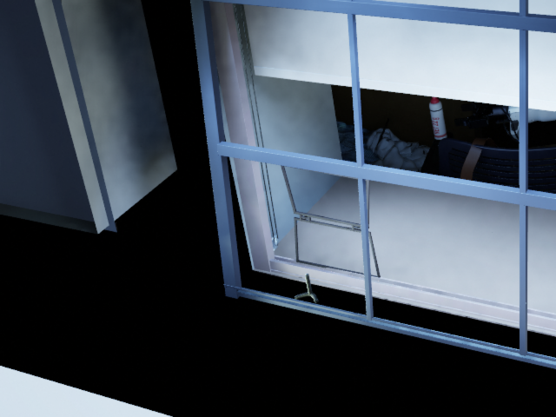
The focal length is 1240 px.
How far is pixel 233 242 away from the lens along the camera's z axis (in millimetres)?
3096

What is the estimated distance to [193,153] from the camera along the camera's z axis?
377.2cm

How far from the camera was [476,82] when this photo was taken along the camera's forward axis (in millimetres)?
2789

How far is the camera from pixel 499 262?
10.435 feet

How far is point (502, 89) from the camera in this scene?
2764 mm

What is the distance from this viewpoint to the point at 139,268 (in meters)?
4.184

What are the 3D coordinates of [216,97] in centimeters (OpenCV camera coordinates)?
(-14.4, -26.1, 292.8)

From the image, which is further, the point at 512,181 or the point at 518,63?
the point at 512,181

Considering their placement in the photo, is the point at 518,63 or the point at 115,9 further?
the point at 115,9

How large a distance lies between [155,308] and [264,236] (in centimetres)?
112.0

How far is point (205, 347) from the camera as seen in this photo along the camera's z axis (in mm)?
4225

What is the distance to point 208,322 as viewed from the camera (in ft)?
13.605

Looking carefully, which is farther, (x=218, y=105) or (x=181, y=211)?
(x=181, y=211)

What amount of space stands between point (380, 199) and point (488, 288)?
54.7 cm

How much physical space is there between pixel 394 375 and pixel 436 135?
75.5cm

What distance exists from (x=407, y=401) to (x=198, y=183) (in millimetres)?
934

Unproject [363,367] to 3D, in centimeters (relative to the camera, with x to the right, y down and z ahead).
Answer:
(26.7, 49.7, 387.8)
